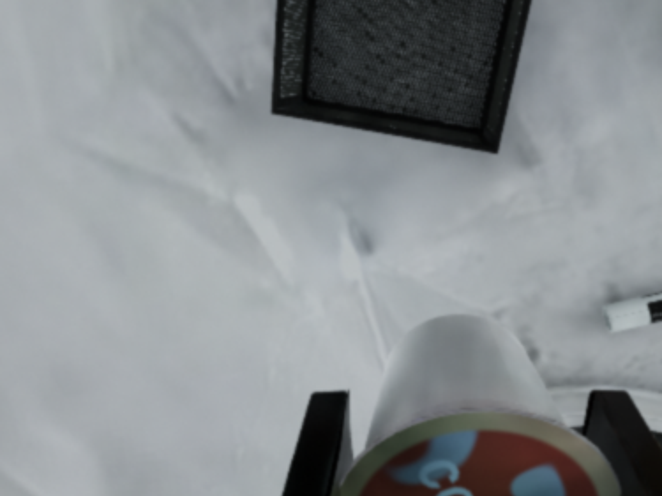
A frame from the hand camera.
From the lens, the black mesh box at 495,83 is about 25.1 centimeters away.
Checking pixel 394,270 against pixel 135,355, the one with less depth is pixel 394,270.
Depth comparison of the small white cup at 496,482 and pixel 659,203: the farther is pixel 659,203.
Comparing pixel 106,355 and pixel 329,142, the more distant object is pixel 106,355.
